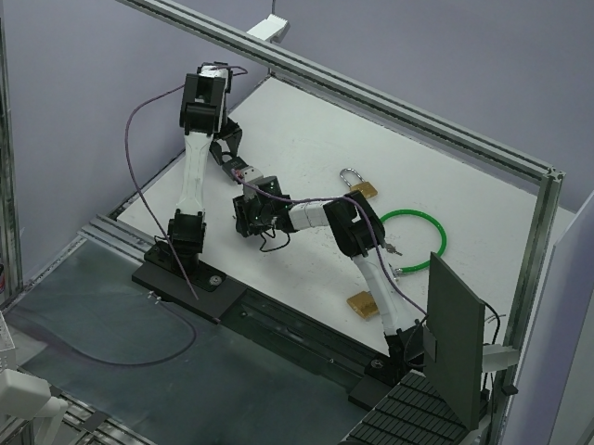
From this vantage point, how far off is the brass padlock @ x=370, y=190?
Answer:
395 centimetres from the camera.
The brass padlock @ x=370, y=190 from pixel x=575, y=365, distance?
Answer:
Around 110 centimetres, point to point.
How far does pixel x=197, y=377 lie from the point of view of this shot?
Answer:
The camera is 348 centimetres from pixel x=197, y=377.
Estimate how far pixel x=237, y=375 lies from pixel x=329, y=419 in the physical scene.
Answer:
Straight line: 24 centimetres.
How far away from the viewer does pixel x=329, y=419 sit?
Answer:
Somewhere near 342 centimetres.
